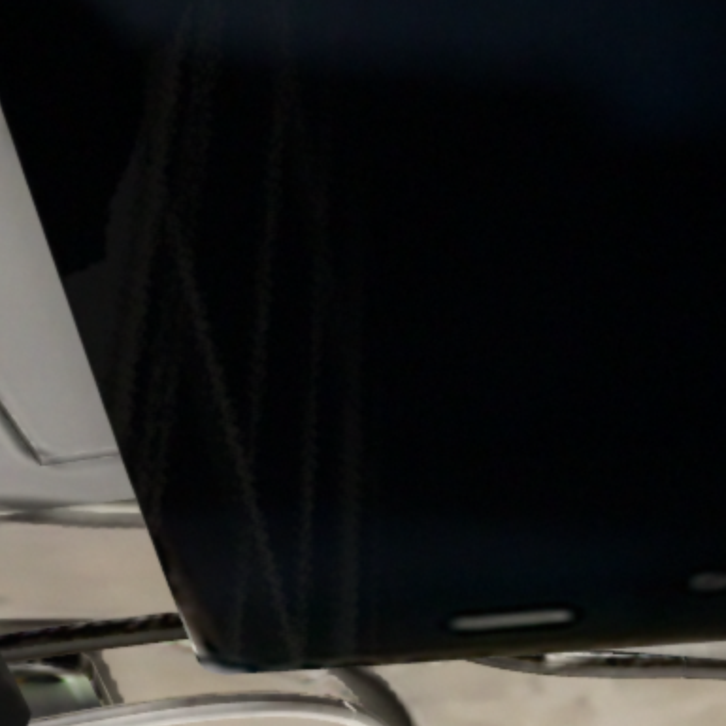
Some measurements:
Query: Tell me if the spot at pixel column 404, row 95 is farther away than the spot at pixel column 306, row 453. True or false?
Result: False
Query: Tell me if the spot at pixel column 478, row 16 is farther away than the spot at pixel column 266, row 700. True or false?
Result: False
Query: Tell me if the spot at pixel column 300, row 347 is farther away than the spot at pixel column 302, row 12. True or false?
Result: True
Query: How far off is the spot at pixel column 478, row 16 from the spot at pixel column 306, row 453? Tell me briefly.
Result: Just about 52 millimetres.
Query: Depth estimate for the spot at pixel column 387, row 453, please. Tell me briefly.
Result: I'd say 157 millimetres.
Query: Q: distance between the spot at pixel column 266, row 700 and the spot at pixel column 404, row 95? Tell me briefly.
Result: Estimated: 109 millimetres.
